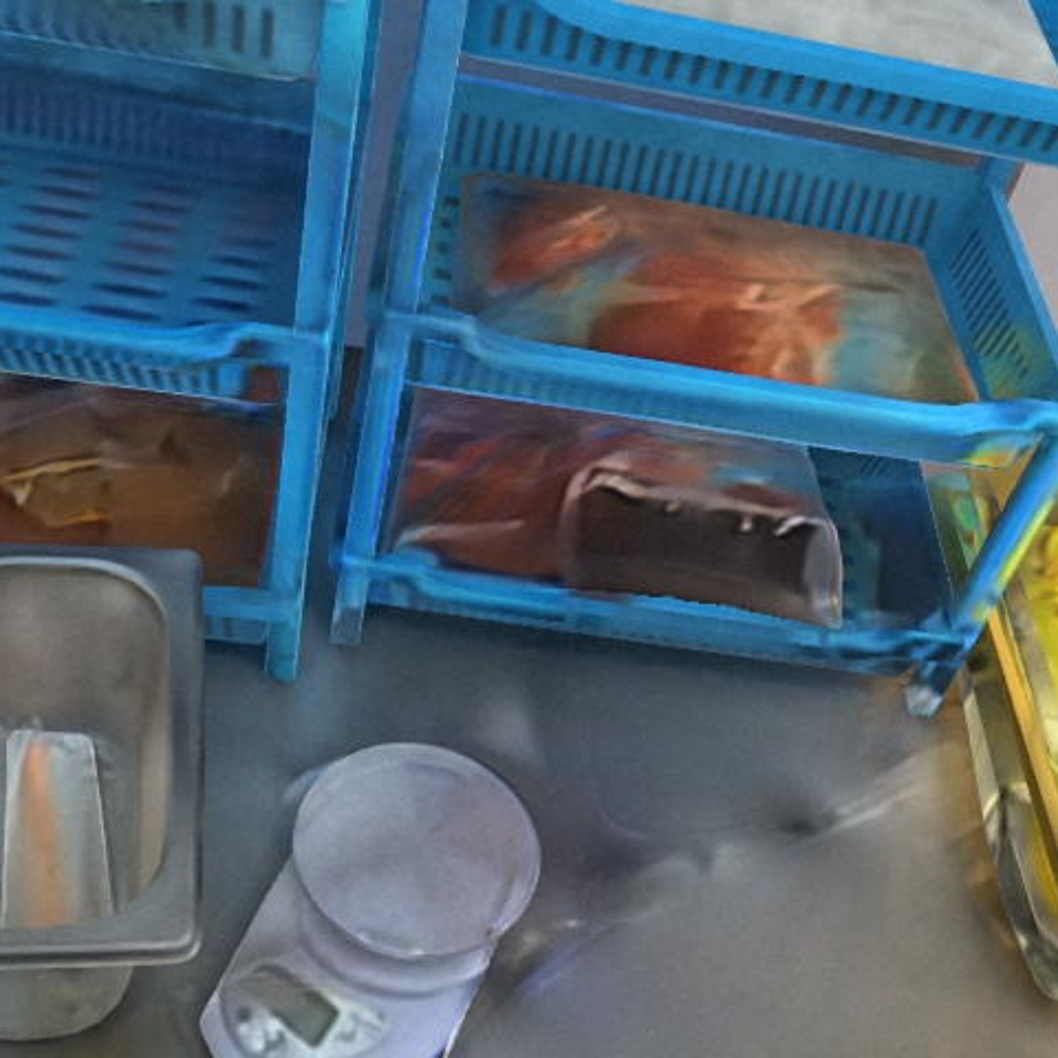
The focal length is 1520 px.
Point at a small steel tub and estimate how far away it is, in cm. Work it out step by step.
Position in the image: (16, 682)
Opposite edges: (37, 544), (37, 1038)
Span in pixels = 1038 − 544 = 494 px
Real span ≈ 17.5 cm
Depth = focal length × real span / span in pixels = 1520 × 17.5 / 494 = 53.8 cm
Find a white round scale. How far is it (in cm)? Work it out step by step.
Position in the image: (342, 920)
Opposite edges: (277, 875), (484, 973)
Span in pixels = √((484 − 277)² + (973 − 875)²) = 229 px
Real span ≈ 8.7 cm
Depth = focal length × real span / span in pixels = 1520 × 8.7 / 229 = 57.7 cm
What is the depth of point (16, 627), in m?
0.580
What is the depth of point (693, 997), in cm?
60.1
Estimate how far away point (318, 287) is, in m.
0.526
